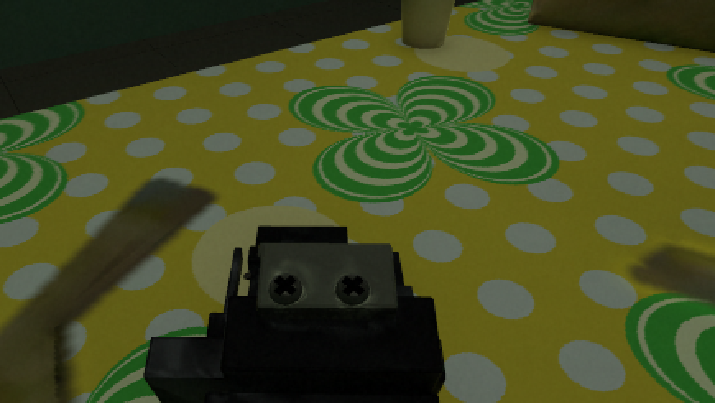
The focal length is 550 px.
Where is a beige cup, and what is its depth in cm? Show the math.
Pixel: (434, 10)
Edge pixels: (401, 13), (452, 13)
Span in the image = 452 − 401 = 51 px
Physical span ≈ 4.5 cm
Depth = focal length × physical span / span in the image = 550 × 4.5 / 51 = 48.5 cm
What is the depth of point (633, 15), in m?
0.508
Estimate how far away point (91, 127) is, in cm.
39.2
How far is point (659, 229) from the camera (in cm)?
30.0
